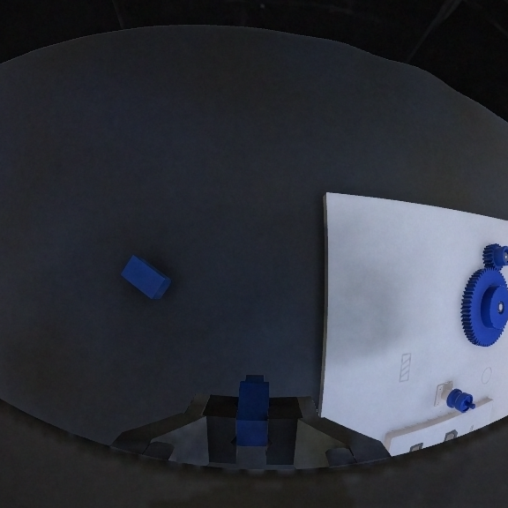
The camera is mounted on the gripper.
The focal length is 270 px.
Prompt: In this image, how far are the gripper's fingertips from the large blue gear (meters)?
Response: 0.176

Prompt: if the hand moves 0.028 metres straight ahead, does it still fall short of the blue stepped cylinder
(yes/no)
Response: Yes.

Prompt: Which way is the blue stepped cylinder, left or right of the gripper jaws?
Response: right

